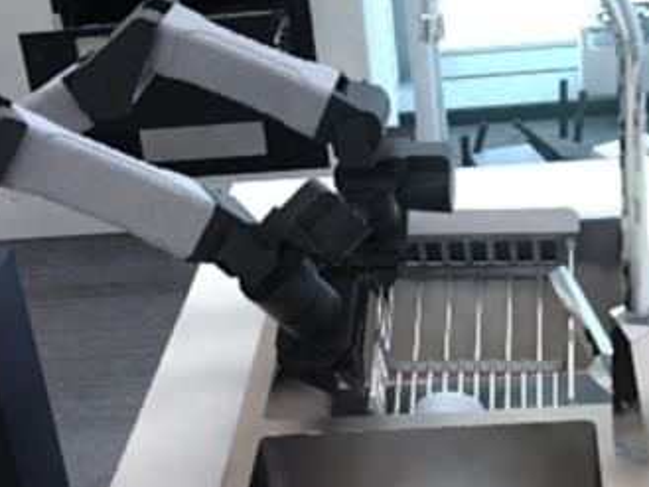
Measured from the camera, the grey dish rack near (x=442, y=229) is 1.69 metres away.
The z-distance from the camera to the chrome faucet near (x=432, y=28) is 1.29 metres.
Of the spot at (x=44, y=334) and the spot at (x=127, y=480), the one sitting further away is the spot at (x=44, y=334).
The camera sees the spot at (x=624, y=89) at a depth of 1.16 metres.
